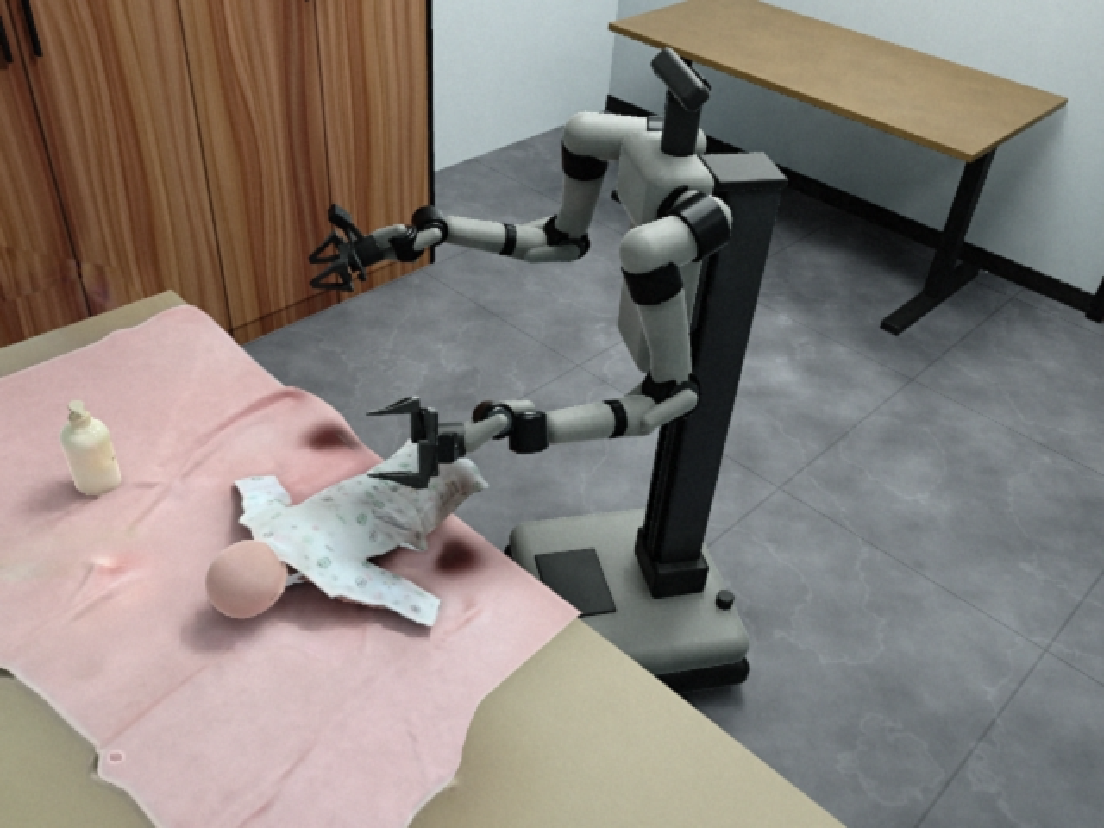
### Width of the cream pump bottle near 90,478 greater than 3.1 cm? (yes/no)
Yes

### Can you tell how far the cream pump bottle near 90,478 is from the camera?
The depth is 167 cm.

### please estimate depth for the baby doll
Roughly 156 cm.

